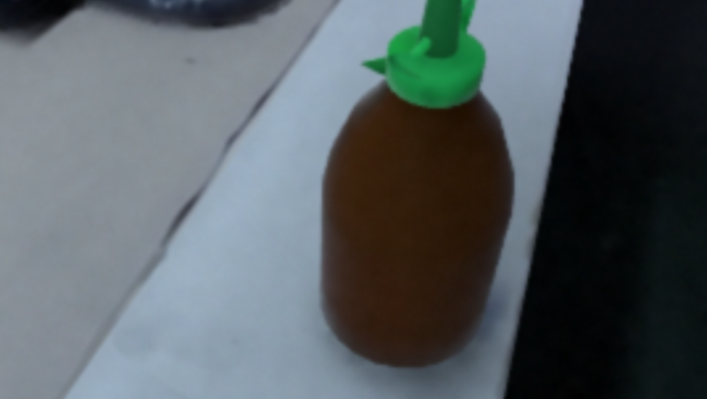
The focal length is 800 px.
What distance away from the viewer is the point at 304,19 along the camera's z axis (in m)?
0.432

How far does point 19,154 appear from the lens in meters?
0.353

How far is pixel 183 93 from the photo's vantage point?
0.386 m

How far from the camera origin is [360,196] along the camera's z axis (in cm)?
23.4

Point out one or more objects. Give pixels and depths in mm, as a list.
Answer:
- brown glue bottle (436, 196): 226 mm

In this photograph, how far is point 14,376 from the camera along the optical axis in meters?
0.276

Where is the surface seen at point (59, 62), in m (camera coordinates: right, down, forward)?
(-0.148, -0.069, 0.399)

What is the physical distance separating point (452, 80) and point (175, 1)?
0.247 metres

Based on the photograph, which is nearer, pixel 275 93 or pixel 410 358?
pixel 410 358

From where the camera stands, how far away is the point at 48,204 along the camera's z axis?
1.091ft

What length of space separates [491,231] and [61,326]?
0.162 metres

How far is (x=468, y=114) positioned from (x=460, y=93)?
0.034ft

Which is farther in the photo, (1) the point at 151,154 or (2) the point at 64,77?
(2) the point at 64,77

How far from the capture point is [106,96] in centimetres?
38.2

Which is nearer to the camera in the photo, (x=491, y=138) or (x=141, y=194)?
(x=491, y=138)

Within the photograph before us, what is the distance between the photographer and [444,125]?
221 millimetres

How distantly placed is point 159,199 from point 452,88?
0.168m

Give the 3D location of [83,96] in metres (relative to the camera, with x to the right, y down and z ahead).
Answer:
(-0.130, -0.050, 0.382)
